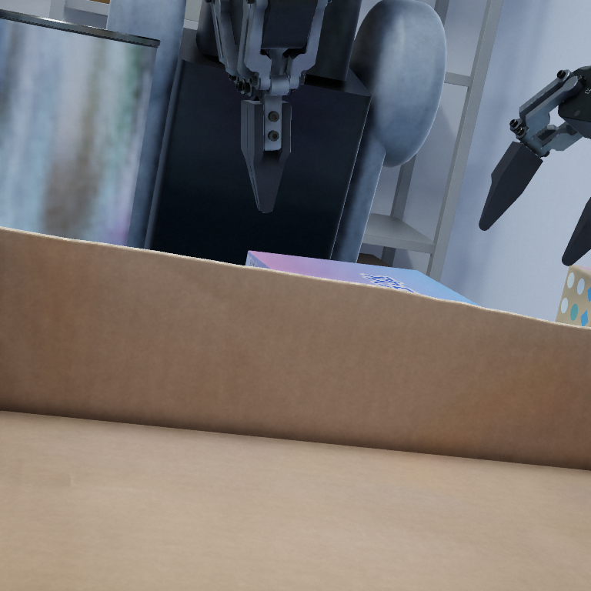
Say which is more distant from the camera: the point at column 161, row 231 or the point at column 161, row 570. The point at column 161, row 231.
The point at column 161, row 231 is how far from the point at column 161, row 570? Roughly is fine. Roughly 57 centimeters.
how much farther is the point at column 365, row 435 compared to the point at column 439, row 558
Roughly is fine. Roughly 10 centimeters.
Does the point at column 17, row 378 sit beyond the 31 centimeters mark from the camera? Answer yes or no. Yes.
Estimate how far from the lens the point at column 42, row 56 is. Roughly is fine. Roughly 46 centimeters.
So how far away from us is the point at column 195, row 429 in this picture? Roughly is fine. Roughly 42 centimeters.
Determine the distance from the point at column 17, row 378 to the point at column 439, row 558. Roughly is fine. Roughly 18 centimeters.
